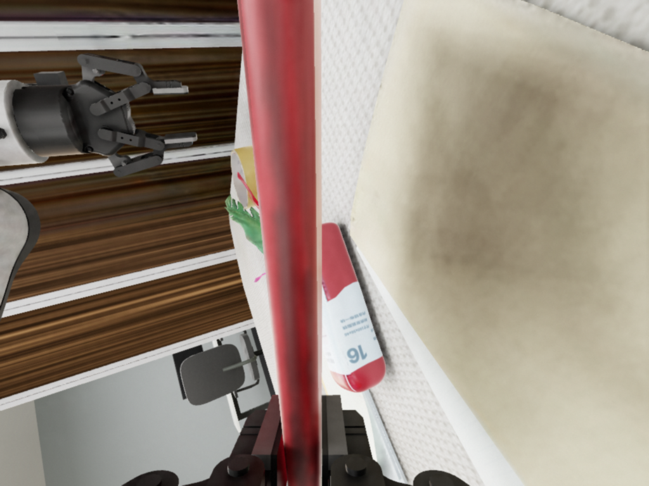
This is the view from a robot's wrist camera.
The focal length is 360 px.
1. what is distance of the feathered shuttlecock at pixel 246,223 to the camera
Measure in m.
approximately 0.464 m
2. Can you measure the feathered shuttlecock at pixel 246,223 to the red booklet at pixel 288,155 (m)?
approximately 0.422 m
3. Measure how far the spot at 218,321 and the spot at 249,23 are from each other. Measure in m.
approximately 1.715 m
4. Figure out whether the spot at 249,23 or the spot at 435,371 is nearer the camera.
the spot at 249,23
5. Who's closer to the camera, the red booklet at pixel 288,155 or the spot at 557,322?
the red booklet at pixel 288,155
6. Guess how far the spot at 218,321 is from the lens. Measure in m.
approximately 1.646 m
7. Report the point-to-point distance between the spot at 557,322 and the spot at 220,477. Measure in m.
approximately 0.148 m
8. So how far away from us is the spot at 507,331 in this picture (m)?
approximately 0.183 m
